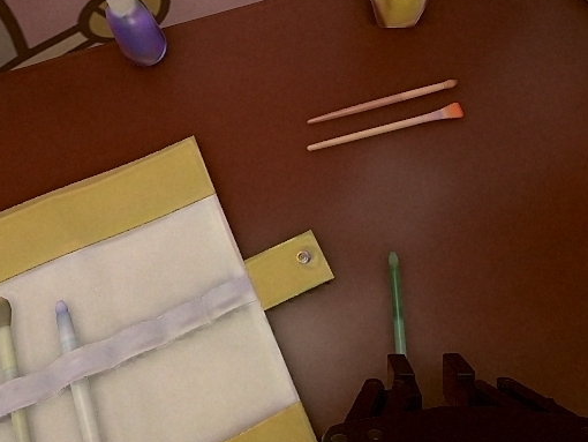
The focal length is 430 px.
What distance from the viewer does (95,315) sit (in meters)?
0.243

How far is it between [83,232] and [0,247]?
48 millimetres

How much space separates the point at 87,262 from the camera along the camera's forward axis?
0.254m

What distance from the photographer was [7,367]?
0.760 feet

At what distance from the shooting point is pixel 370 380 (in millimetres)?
164

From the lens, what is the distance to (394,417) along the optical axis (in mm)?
130

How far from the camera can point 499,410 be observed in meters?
0.131

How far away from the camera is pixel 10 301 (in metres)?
0.248

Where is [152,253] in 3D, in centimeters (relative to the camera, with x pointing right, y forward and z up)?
(-8.2, 25.5, -1.9)

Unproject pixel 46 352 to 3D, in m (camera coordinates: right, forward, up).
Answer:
(-0.132, 0.238, -0.070)

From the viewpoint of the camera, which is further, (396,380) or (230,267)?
(230,267)

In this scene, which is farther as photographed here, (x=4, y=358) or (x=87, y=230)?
(x=87, y=230)

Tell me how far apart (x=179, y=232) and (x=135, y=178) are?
48 mm

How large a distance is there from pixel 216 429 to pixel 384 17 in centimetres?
28.5

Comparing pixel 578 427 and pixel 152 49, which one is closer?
pixel 578 427

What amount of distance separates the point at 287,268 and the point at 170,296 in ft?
0.222

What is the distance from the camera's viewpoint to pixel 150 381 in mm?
231

